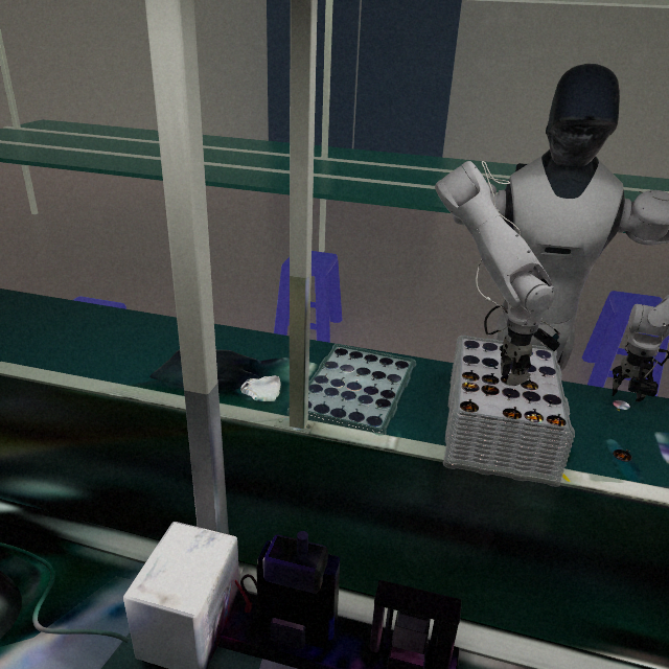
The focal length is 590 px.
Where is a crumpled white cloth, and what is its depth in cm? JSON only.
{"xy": [263, 386], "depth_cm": 174.4}
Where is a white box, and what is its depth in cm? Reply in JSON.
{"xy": [187, 603], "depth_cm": 93.2}
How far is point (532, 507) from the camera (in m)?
1.39
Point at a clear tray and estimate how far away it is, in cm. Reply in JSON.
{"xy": [399, 386], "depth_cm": 178.5}
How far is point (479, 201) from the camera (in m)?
1.44
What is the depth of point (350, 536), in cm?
128.8
